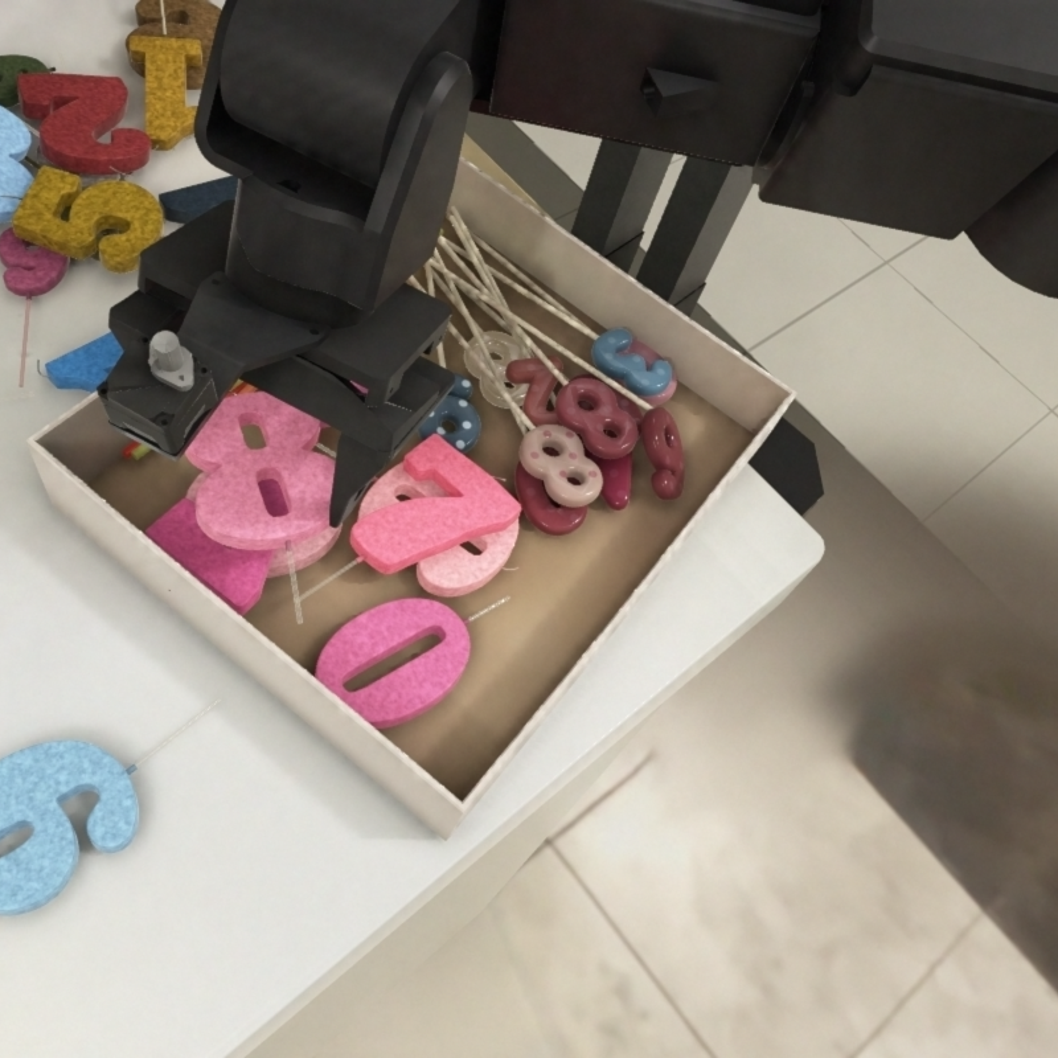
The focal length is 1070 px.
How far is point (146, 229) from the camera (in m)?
0.567
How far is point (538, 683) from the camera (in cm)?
49.9
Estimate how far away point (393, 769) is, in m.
0.437
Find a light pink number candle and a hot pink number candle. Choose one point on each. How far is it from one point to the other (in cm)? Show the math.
Light pink number candle: at (442, 575), depth ≈ 50.4 cm
Hot pink number candle: at (411, 693), depth ≈ 47.2 cm
Gap in the image plane ≈ 5.2 cm
Depth gap = 50.4 - 47.2 = 3.2 cm
Total distance = √(gap in the image plane² + depth gap²) = √(5.2² + 3.2²) = 6.1 cm
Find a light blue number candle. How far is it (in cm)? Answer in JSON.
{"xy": [46, 780], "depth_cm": 42.5}
